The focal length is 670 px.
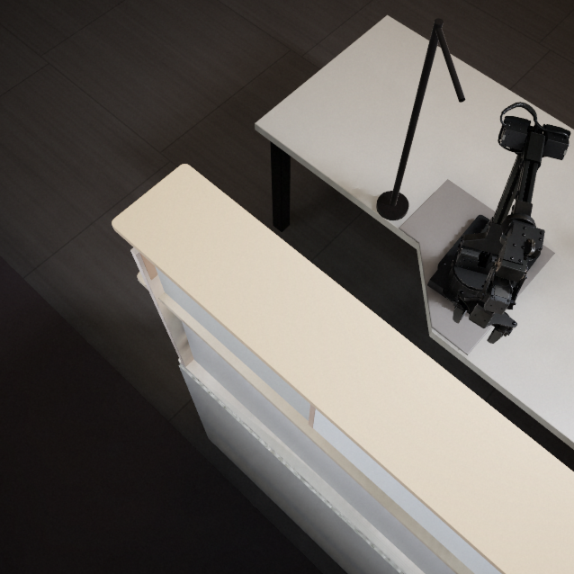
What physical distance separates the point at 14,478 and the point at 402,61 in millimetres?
1392

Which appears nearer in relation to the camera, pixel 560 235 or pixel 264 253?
pixel 264 253

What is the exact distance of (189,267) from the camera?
79.1cm

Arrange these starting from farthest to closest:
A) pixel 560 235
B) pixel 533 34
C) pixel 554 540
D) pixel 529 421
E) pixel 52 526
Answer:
1. pixel 533 34
2. pixel 529 421
3. pixel 52 526
4. pixel 560 235
5. pixel 554 540

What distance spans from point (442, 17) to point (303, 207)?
940mm

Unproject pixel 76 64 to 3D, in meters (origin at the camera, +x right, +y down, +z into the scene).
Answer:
(-0.705, -0.747, 2.236)

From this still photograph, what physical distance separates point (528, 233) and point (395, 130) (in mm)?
680

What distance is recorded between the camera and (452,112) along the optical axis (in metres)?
1.580

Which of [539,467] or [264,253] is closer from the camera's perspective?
[539,467]

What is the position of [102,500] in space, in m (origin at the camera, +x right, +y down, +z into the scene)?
(-0.440, 0.508, 1.585)

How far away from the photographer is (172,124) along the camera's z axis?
6.948 feet

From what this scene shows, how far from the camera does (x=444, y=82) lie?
5.327 ft

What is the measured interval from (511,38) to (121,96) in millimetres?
1340

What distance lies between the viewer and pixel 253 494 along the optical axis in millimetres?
1598

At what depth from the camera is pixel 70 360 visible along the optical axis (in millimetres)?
1747

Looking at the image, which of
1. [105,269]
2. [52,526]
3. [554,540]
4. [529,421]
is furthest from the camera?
[105,269]

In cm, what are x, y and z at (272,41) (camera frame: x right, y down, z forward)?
(-5.1, -84.0, 228.5)

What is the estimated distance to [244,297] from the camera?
0.773m

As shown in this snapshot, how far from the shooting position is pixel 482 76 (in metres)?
1.633

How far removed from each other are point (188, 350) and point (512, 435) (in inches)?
23.00

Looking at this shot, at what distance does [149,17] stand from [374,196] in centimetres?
132.8

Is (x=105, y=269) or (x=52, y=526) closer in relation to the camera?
(x=52, y=526)

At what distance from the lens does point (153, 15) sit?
2342mm
